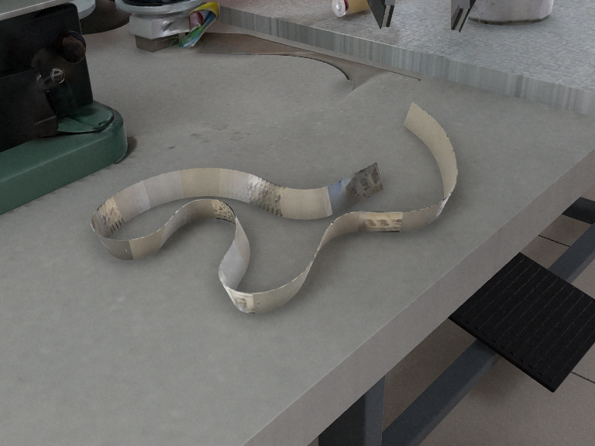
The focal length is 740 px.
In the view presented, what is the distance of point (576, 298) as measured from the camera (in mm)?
1393

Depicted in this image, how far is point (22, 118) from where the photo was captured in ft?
1.427

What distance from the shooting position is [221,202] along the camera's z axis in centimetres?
38.9

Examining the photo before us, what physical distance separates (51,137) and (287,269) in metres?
0.185

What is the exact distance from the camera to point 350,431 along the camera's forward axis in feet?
3.173

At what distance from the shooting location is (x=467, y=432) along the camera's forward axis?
1.233 m

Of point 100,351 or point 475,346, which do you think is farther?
point 475,346

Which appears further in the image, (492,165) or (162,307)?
(492,165)

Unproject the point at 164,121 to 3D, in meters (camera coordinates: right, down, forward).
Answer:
(-0.094, -0.072, 0.517)

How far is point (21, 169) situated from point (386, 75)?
0.294 metres

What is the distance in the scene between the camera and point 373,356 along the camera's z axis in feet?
1.078

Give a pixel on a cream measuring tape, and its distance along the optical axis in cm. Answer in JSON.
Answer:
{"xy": [309, 204], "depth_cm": 39.9}

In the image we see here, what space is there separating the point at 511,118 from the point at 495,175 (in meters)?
0.084

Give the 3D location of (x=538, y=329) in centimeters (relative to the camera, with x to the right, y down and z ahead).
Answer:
(42.6, 18.8, 132.1)

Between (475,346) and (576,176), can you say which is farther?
(475,346)

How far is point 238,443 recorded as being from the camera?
10.66 inches

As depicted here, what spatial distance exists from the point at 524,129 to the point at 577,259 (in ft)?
3.623

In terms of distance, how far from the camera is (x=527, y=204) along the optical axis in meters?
0.411

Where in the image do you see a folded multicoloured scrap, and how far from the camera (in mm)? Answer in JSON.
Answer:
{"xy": [197, 25], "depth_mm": 650}
